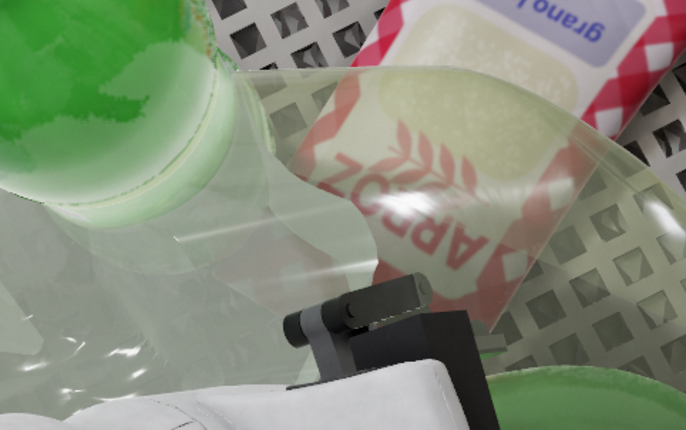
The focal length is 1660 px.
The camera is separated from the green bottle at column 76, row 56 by 48.2 centimeters.
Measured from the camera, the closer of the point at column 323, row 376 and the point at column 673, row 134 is the point at column 323, row 376.
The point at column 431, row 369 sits 43.6 centimeters from the camera.
